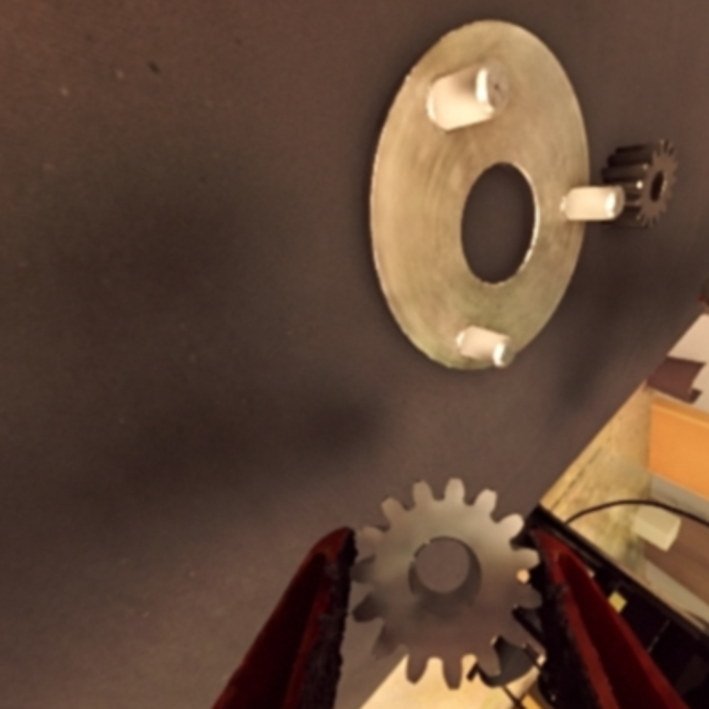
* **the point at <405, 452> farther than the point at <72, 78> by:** 0.075 metres
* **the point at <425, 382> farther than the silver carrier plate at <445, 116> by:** 0.045 metres
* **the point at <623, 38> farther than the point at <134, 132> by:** 0.065 metres
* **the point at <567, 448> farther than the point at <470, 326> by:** 0.096 metres
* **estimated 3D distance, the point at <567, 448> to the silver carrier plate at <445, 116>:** 0.260 metres
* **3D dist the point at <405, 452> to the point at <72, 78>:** 0.166 metres
